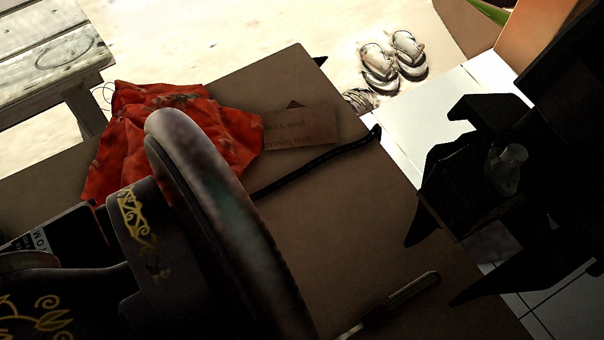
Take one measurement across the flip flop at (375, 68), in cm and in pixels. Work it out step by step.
Real span ≈ 8.7 cm
Edge pixels: (364, 72), (393, 63)
Span in the image = √((393 - 364)² + (72 - 63)²) = 30 px
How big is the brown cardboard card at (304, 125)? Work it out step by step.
Real span ≈ 6.0 cm
Edge pixels: (263, 130), (336, 122)
Span in the image = √((336 - 263)² + (130 - 122)²) = 73 px
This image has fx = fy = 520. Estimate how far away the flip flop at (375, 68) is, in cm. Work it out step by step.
Distance from the camera = focal length × real span / span in the image = 520 × 8.7 / 30 = 150.8 cm
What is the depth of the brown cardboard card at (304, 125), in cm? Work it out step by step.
Distance from the camera = focal length × real span / span in the image = 520 × 6.0 / 73 = 42.7 cm
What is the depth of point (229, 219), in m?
0.16
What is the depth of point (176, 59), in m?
1.54
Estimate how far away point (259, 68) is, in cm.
45.6
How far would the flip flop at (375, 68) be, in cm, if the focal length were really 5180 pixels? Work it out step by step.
Distance from the camera = focal length × real span / span in the image = 5180 × 8.7 / 30 = 1502.2 cm
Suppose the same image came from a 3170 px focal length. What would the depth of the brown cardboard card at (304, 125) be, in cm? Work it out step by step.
Distance from the camera = focal length × real span / span in the image = 3170 × 6.0 / 73 = 260.5 cm
